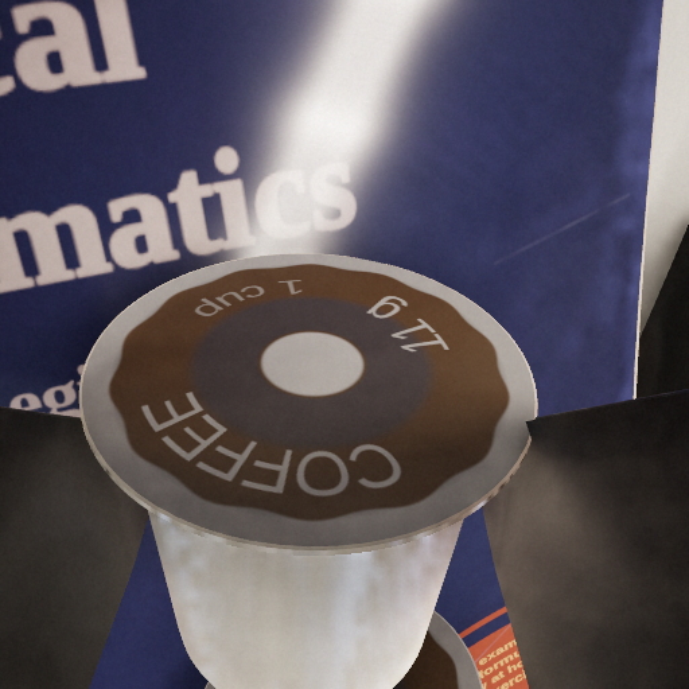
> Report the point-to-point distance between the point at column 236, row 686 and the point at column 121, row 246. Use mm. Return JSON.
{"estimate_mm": 62}
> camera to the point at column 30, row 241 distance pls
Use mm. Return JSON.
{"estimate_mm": 106}
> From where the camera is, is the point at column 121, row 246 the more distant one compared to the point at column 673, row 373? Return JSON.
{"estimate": false}
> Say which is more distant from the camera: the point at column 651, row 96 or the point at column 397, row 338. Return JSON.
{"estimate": "point at column 651, row 96"}
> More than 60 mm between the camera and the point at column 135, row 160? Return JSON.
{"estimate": true}
